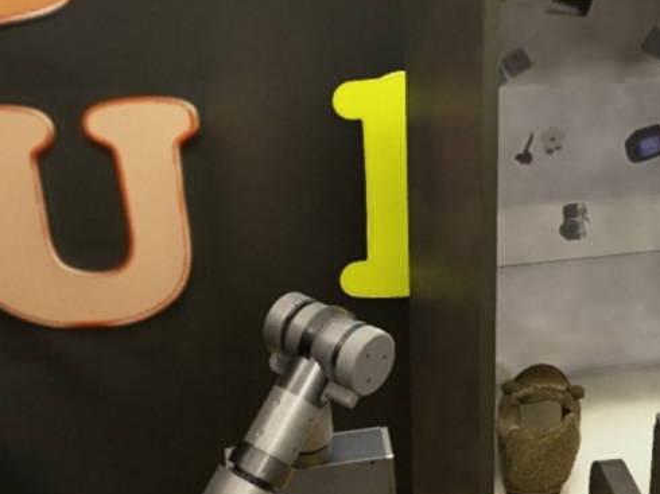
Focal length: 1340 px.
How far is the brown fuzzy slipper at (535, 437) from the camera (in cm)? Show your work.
Physical size ≈ 8.9 cm
Edge pixels: (497, 435), (581, 440)
Size in the image = √((581 - 497)² + (440 - 435)²) = 84 px
Depth = focal length × physical size / size in the image = 1340 × 8.9 / 84 = 142.0 cm
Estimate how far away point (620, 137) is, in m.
1.52
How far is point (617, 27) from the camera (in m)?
1.46
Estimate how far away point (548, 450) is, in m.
1.36
